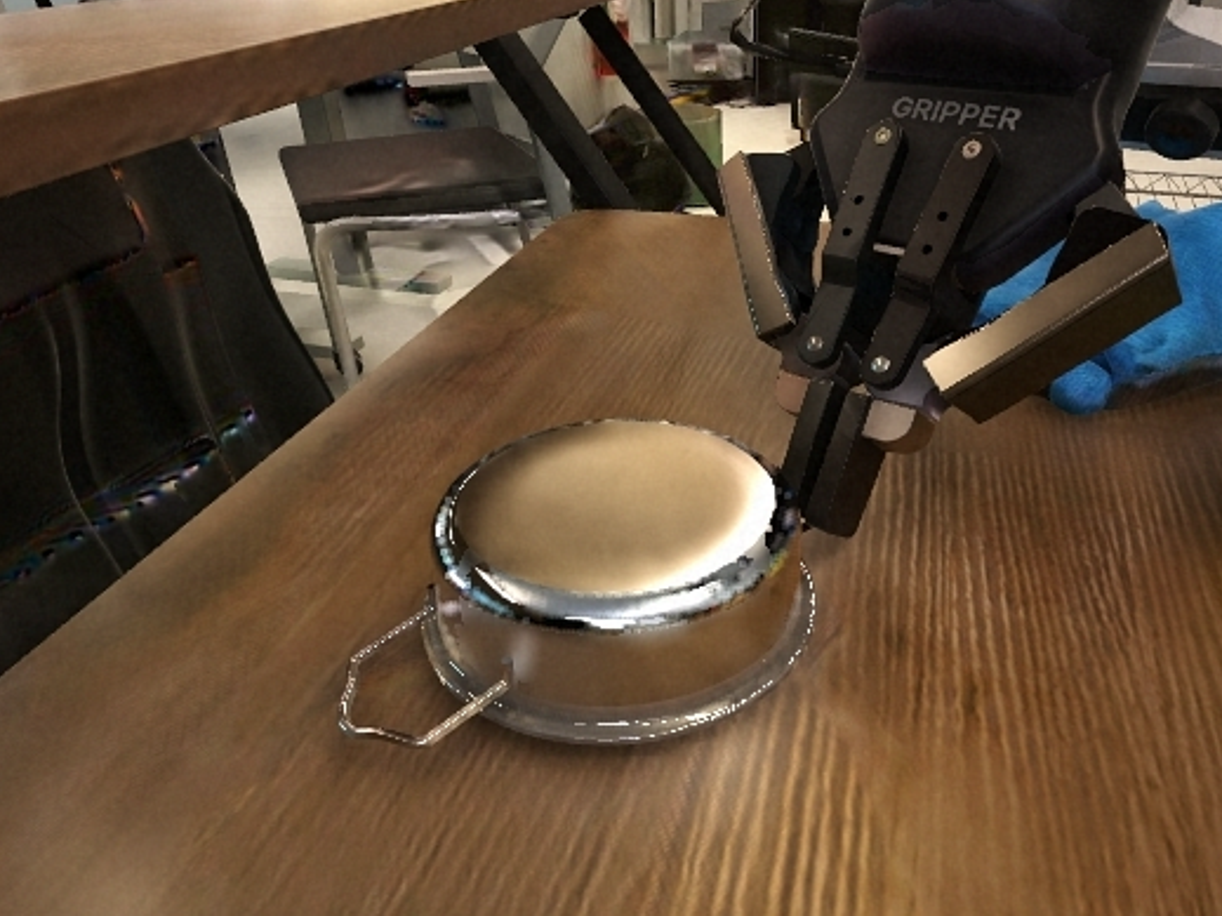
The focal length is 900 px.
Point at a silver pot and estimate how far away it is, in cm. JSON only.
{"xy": [667, 542], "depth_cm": 19.7}
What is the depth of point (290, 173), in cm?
152.1
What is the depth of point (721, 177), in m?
0.264
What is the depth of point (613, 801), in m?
0.180
